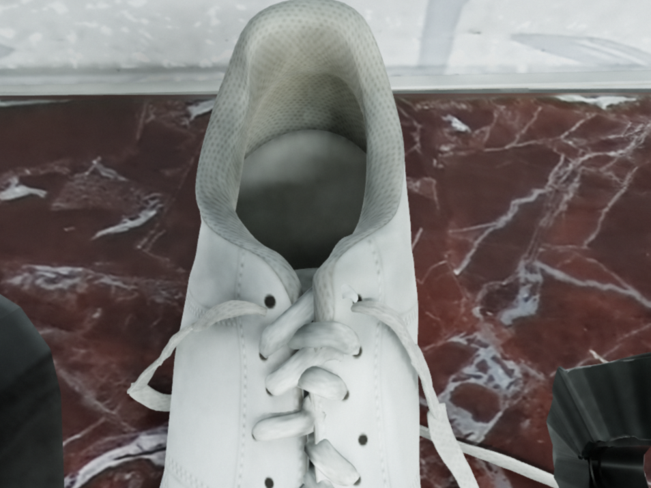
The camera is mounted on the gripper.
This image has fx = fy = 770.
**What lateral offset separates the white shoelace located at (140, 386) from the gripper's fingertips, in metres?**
0.050 metres left or so.

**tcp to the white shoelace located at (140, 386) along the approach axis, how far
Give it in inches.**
7.2 inches more.

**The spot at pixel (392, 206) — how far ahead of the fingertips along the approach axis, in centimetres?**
About 13.7 centimetres, forward only.

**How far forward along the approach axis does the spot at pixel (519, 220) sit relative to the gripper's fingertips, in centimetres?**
26.6 centimetres more.

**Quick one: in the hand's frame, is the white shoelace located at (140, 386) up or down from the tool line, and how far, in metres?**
Shift 0.054 metres down.

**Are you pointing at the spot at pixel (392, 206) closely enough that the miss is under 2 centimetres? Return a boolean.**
False

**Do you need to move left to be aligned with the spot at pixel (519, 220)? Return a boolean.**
False

